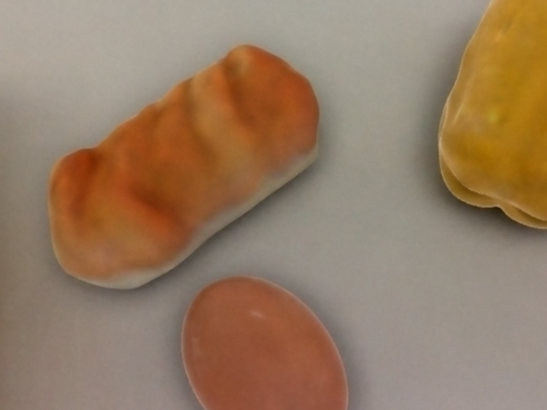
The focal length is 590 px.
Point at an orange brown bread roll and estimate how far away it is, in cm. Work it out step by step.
Location: (238, 112)
Opposite edges: (54, 252), (312, 88)
Apparent size = √((312 − 54)² + (252 − 88)²) = 306 px
Physical size ≈ 11.0 cm
Depth = focal length × physical size / apparent size = 590 × 11.0 / 306 = 21.2 cm
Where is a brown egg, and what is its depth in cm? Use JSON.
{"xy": [279, 355], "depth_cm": 16.7}
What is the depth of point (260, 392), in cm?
16.4
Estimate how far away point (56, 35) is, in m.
0.299
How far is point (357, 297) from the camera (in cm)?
21.5
